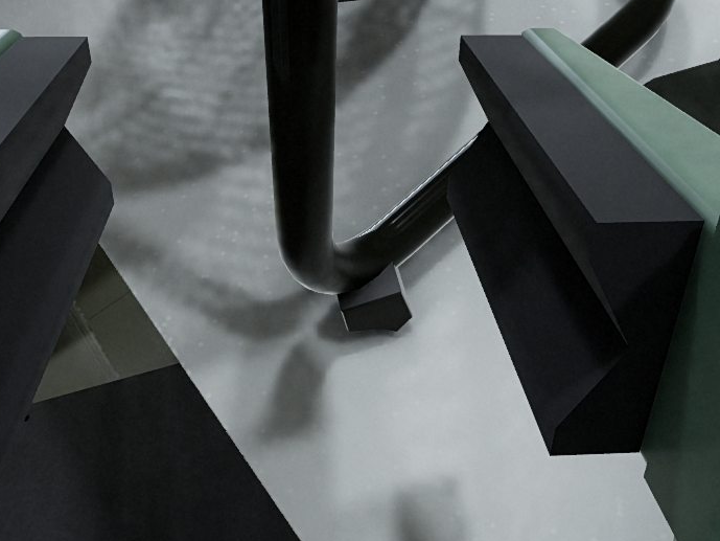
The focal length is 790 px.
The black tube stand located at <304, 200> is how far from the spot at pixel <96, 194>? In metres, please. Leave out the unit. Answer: 0.052
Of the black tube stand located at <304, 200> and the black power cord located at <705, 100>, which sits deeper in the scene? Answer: black power cord
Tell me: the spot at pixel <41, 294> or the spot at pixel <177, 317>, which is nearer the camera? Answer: spot at pixel <41, 294>
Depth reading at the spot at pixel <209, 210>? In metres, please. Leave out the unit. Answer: 0.225
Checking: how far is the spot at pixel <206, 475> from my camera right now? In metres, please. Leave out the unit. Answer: 0.680
